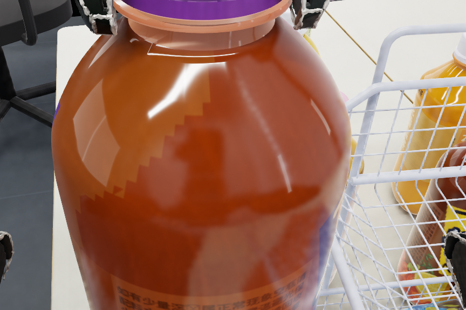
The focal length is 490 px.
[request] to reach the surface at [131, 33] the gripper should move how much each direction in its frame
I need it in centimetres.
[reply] Left: 1.6 cm, up: 3.6 cm and forward: 0.9 cm.
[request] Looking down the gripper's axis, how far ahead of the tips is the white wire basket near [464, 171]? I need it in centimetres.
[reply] 13.6 cm.
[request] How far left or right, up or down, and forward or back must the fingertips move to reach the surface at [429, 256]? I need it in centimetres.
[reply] Right: 13.7 cm, down: 16.5 cm and forward: 17.7 cm.
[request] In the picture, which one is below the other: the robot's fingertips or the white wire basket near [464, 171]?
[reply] The robot's fingertips.
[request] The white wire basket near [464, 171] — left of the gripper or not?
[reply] No.
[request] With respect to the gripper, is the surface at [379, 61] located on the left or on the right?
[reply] Right.
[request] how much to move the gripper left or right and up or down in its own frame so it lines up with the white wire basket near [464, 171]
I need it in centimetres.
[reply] Right: 12.0 cm and down: 7.2 cm.
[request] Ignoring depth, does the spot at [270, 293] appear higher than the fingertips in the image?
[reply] No.
